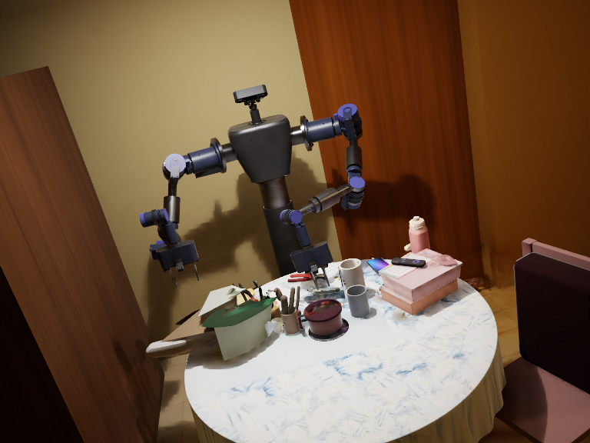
Comparing how far the pink storage box at (422, 283) and point (232, 213) are from the camera, the nearer is the pink storage box at (422, 283).
The distance between the lens and the grey cup at (354, 292) is 7 ft.
The z-distance from the camera to the printed paper at (393, 272) is 7 ft.
